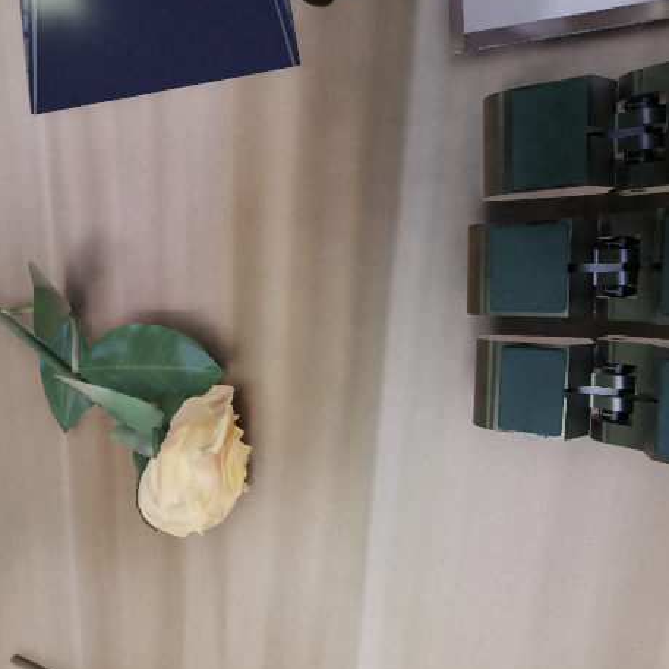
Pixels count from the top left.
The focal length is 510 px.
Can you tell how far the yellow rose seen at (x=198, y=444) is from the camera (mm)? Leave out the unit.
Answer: 169
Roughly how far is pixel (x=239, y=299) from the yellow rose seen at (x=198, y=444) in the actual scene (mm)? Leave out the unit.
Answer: 55
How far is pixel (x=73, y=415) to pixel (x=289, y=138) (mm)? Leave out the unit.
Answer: 151
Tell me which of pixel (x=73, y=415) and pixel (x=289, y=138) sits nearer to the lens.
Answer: pixel (x=289, y=138)
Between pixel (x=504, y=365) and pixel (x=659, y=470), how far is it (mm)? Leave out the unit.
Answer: 76
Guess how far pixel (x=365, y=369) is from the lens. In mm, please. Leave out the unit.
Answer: 182
